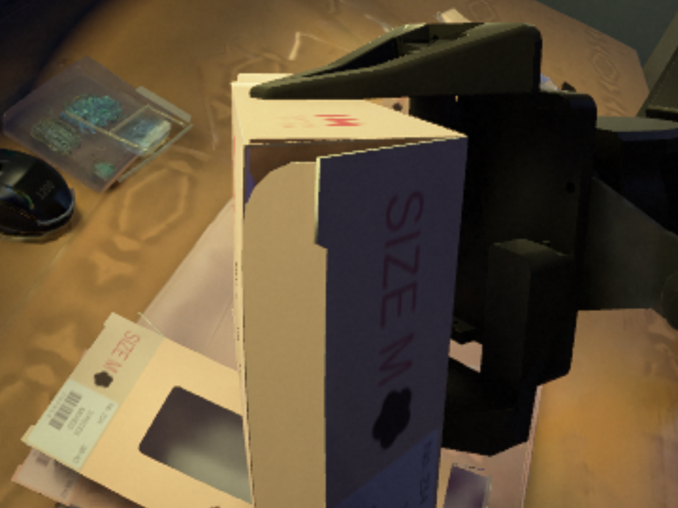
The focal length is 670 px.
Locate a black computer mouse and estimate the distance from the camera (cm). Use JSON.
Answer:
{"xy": [2, 181], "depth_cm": 47.4}

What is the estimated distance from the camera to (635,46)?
1.589m

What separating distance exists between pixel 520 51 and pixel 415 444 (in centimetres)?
11.8

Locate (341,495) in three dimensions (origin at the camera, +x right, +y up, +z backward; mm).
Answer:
(0, -35, -94)

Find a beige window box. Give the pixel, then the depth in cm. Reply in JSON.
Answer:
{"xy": [125, 388], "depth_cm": 33.7}

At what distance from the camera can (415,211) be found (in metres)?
0.094

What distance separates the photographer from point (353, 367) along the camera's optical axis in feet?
0.294

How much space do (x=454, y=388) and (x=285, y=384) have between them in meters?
0.148

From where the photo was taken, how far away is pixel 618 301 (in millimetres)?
203

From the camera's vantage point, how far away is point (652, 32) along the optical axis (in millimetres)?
1552

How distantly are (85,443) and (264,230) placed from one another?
27.1 centimetres

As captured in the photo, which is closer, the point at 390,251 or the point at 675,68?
the point at 390,251

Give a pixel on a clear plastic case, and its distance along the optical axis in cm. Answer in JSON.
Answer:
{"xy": [76, 104], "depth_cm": 58.8}

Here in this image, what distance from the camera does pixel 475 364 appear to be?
0.530m

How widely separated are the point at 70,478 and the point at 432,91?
0.898 ft

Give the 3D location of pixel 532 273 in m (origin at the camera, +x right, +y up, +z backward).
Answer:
(0.059, -0.006, -0.201)

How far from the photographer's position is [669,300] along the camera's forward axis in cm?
16.4

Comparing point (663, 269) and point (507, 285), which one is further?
point (507, 285)

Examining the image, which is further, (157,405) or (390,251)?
(157,405)

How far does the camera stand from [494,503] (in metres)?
0.440
